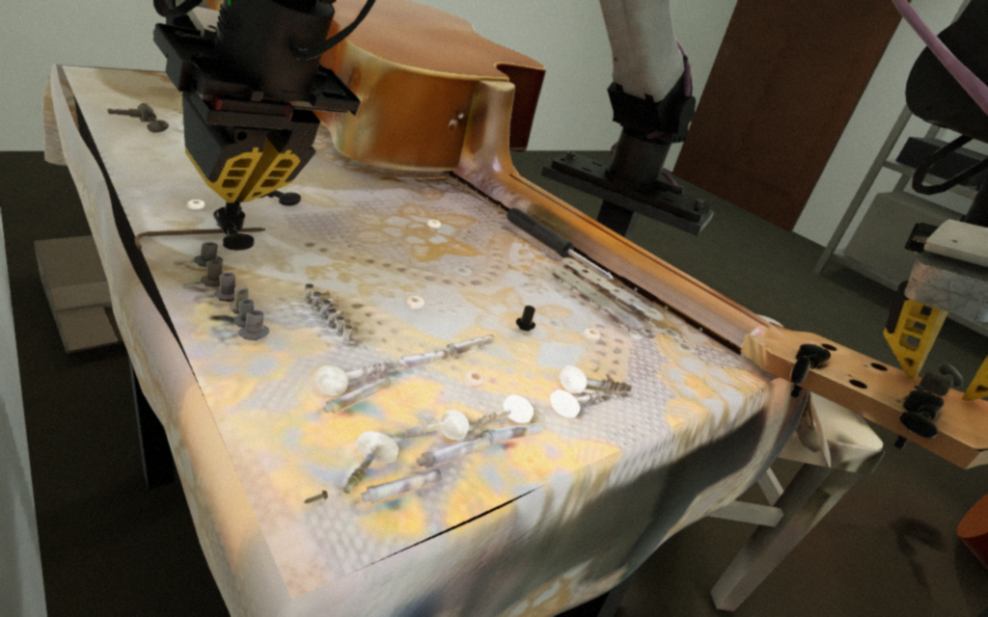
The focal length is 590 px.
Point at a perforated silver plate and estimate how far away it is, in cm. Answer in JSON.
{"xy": [578, 268], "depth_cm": 48.8}
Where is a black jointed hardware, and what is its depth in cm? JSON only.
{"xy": [233, 211], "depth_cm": 40.7}
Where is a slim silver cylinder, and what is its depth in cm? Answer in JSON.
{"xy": [392, 491], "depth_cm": 25.9}
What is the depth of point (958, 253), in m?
0.31
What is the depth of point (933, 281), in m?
0.31
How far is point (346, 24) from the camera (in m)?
0.61
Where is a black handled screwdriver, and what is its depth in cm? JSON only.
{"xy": [540, 229], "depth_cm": 53.0}
